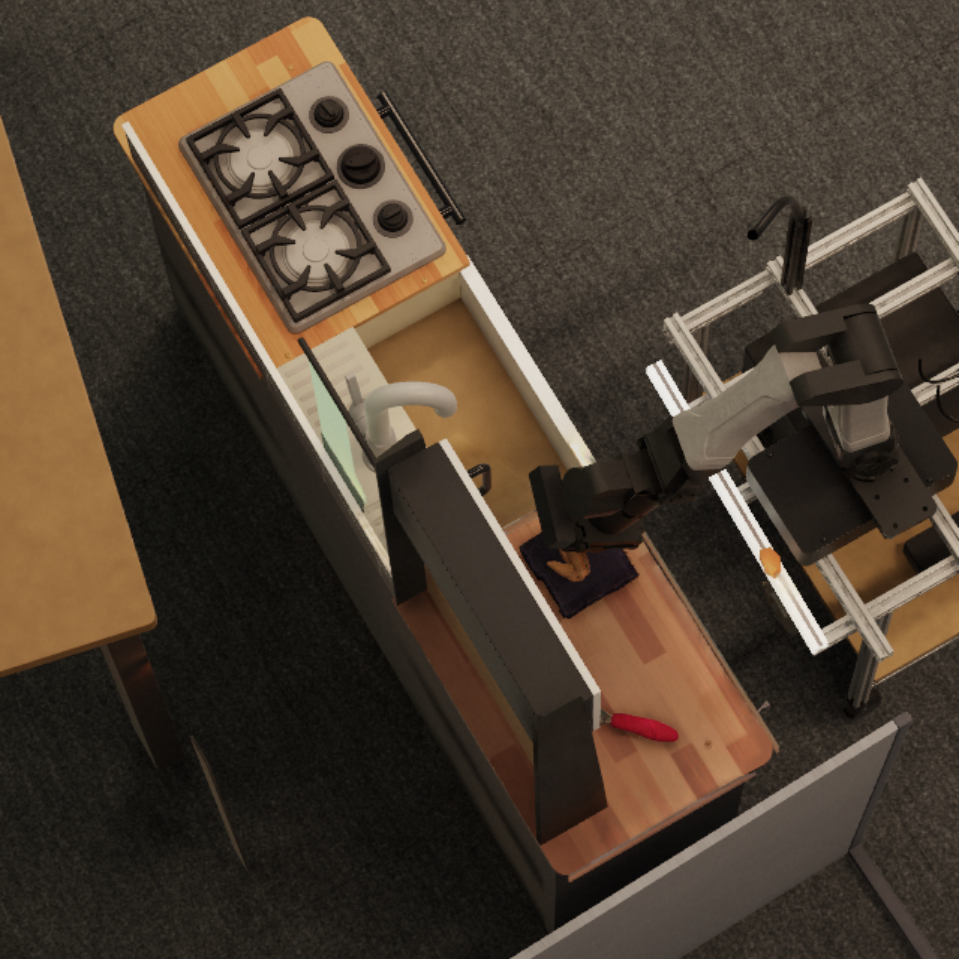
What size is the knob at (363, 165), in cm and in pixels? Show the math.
Actual size ≈ 4.8 cm
Edge pixels: (340, 165), (380, 165)
Size in pixels = 380 - 340 = 40 px
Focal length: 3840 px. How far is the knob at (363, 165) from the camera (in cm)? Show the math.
Depth = focal length · actual size / size in pixels = 3840 · 4.8 / 40 = 460.8 cm
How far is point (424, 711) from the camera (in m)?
4.876
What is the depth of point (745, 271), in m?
5.144
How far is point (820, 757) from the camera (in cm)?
493.2
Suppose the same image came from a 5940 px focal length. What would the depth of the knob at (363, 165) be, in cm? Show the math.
Depth = focal length · actual size / size in pixels = 5940 · 4.8 / 40 = 712.8 cm
